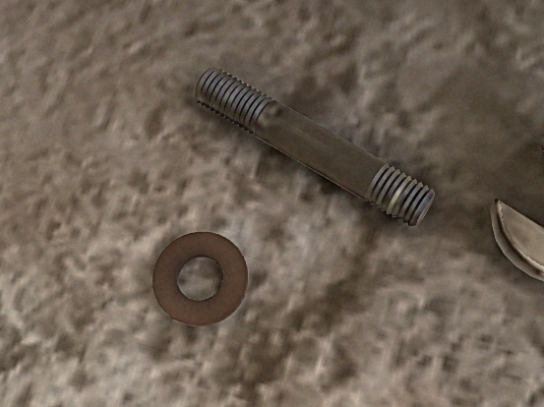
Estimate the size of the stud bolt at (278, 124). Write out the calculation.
True size: about 6.4 cm
Endpoints: (199, 78), (426, 211)
Size in pixels = sqrt((426 - 199)^2 + (211 - 78)^2) = 263 px
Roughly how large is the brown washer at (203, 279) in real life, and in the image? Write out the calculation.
True size: about 2.3 cm
Endpoints: (152, 279), (248, 279)
Size in pixels = 248 - 152 = 96 px
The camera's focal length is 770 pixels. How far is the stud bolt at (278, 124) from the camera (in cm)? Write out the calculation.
Distance = focal length * true size / size in pixels = 770 * 6.4 / 263 = 18.7 cm
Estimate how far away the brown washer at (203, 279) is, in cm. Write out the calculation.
Distance = focal length * true size / size in pixels = 770 * 2.3 / 96 = 18.4 cm
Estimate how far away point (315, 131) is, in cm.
18.1
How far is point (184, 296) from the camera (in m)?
0.182
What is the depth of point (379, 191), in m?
0.176
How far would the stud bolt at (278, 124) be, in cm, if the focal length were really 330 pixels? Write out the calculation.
Distance = focal length * true size / size in pixels = 330 * 6.4 / 263 = 8.0 cm
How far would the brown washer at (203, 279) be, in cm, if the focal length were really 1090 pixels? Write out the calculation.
Distance = focal length * true size / size in pixels = 1090 * 2.3 / 96 = 26.1 cm
